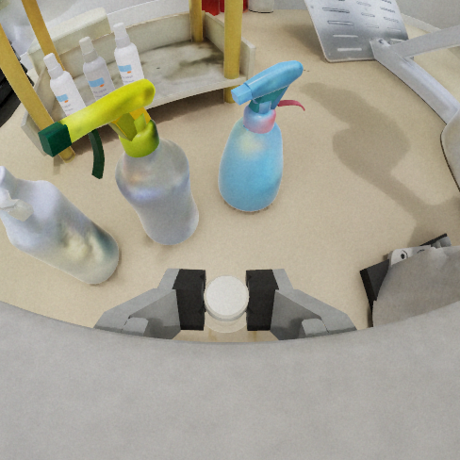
Planning a pinch grasp: is the blue spray bottle at column 240, row 188 narrower than the 4.6 cm finger gap? Reply YES or NO.
NO

Measure the straight-line distance from the small grey spray bottle at column 95, row 73 to the translucent spray bottle at column 47, row 227. Answer in centimetres.
24.8

Estimate how far from the lens the small grey spray bottle at column 95, row 73 is. Answer in centimetres.
26.9

